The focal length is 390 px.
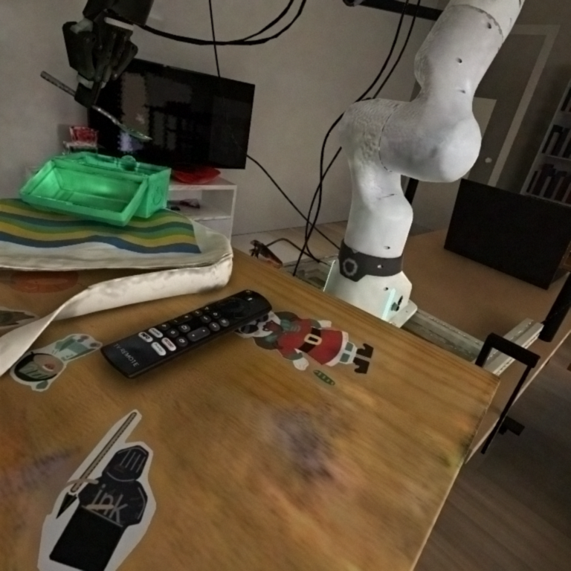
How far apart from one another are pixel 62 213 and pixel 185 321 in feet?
1.07

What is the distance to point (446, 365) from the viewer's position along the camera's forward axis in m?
0.35

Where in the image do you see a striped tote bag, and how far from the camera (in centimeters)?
(195,244), 49.3 centimeters

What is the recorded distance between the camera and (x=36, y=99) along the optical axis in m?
2.02

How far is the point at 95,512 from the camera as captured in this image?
0.605 ft

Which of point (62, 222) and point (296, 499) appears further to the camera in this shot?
point (62, 222)

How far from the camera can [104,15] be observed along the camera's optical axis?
45.2 centimetres

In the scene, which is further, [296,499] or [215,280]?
[215,280]

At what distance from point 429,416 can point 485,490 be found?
1.45 metres

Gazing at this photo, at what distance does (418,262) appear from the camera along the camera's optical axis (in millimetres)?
1251

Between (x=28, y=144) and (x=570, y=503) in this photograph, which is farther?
(x=28, y=144)

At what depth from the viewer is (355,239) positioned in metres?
0.69

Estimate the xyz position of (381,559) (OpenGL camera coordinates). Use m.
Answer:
(0.047, -0.133, -0.187)

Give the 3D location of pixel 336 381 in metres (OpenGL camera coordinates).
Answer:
(0.040, -0.075, -0.303)

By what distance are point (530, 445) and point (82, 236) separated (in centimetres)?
192.0

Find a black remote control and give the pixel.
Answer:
(206,321)

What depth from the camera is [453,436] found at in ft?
0.89

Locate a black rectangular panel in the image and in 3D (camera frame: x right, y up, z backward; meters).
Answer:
[512,230], at (0.722, 0.174, -1.228)

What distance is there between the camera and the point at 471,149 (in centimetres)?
54.9

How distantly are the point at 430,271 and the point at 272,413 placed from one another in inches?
41.61
